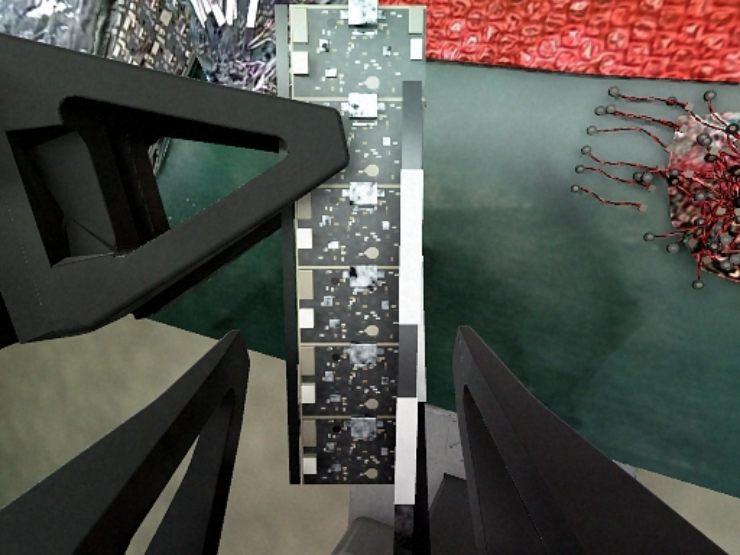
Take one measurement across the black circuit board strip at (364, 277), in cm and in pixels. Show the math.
Physical size ≈ 3.5 cm
Opposite edges: (296, 278), (423, 277)
Apparent size = √((423 − 296)² + (278 − 277)²) = 127 px
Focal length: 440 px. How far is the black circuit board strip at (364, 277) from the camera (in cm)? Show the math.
Distance = focal length × physical size / apparent size = 440 × 3.5 / 127 = 12.1 cm
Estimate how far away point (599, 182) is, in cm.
23.2
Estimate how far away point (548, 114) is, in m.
0.237
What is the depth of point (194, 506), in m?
0.100
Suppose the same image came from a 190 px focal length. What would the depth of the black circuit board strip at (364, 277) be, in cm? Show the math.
Distance = focal length × physical size / apparent size = 190 × 3.5 / 127 = 5.2 cm
